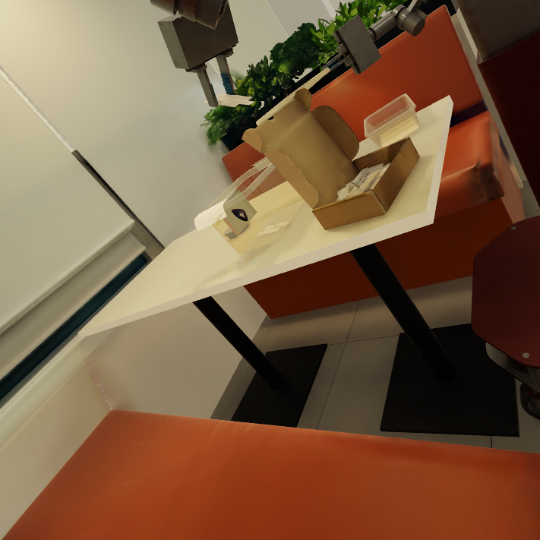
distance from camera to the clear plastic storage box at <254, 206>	0.820 meters
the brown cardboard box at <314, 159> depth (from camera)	0.741 meters
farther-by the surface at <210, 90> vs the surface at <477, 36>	0.191 meters
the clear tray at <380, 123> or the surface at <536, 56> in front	the surface at <536, 56>
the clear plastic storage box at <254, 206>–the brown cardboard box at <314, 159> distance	0.173 meters
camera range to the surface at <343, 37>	1.031 meters
